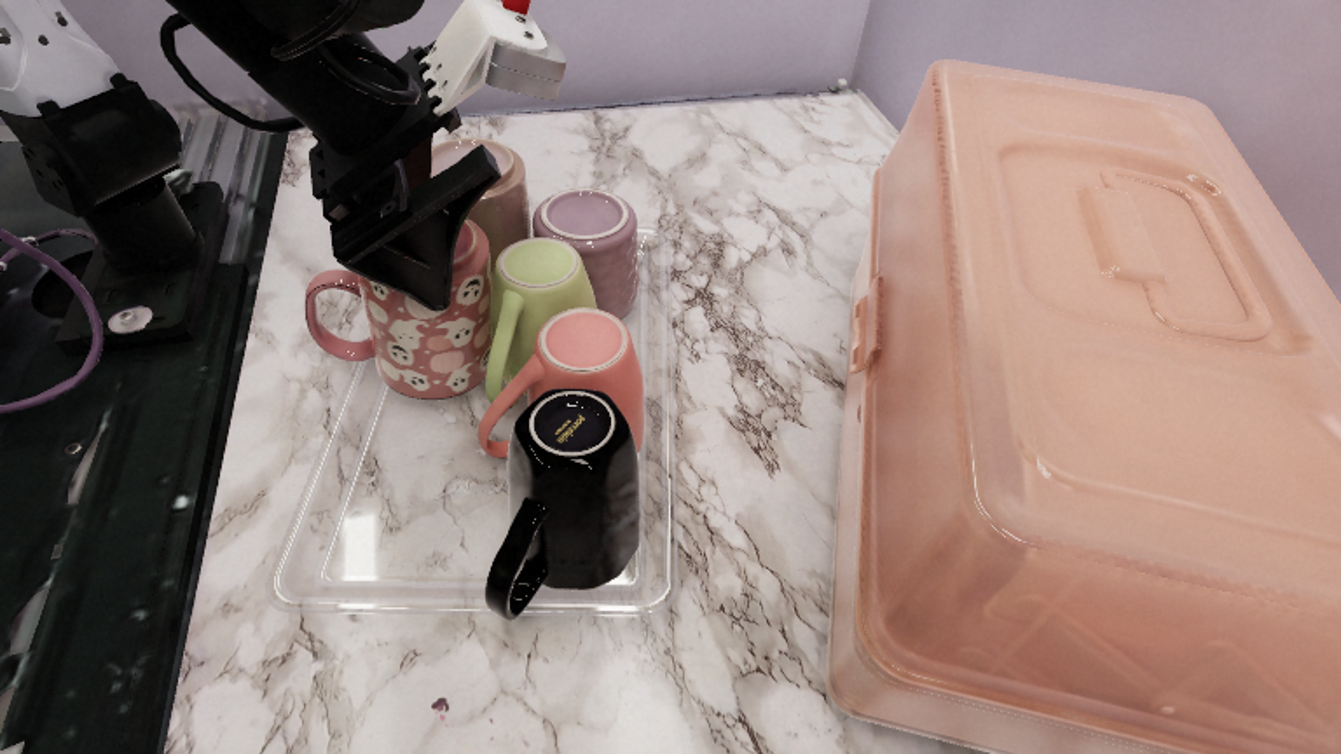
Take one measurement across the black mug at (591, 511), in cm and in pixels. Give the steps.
True span ≈ 8.1 cm
Opposite edges: (508, 498), (640, 519)
Span in pixels = √((640 - 508)² + (519 - 498)²) = 134 px
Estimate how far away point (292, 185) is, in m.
0.682
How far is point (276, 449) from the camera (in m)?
0.475
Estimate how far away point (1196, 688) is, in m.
0.254
